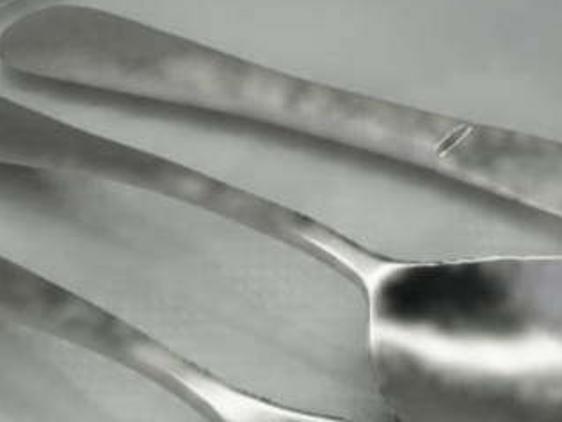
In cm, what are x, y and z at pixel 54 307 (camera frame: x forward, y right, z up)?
(21.2, -2.7, -1.2)

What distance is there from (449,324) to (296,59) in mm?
81

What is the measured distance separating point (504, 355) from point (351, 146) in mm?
58

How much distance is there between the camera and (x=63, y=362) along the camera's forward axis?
0.733ft

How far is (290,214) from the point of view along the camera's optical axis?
216mm

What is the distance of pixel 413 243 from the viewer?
22.6 cm

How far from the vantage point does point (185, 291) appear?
0.229 metres

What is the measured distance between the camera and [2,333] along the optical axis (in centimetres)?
23.2

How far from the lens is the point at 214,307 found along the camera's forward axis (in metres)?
0.225

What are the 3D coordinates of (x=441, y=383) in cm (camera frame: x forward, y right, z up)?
(19.5, 1.8, -1.9)

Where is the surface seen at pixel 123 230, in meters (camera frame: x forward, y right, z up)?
(0.245, -0.022, -0.003)

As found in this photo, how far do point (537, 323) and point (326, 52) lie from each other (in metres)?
0.084

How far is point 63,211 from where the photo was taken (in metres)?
0.253

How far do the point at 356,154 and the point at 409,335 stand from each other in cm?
5.1

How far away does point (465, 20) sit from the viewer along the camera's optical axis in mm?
270

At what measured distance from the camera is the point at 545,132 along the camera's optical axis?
23.9 cm
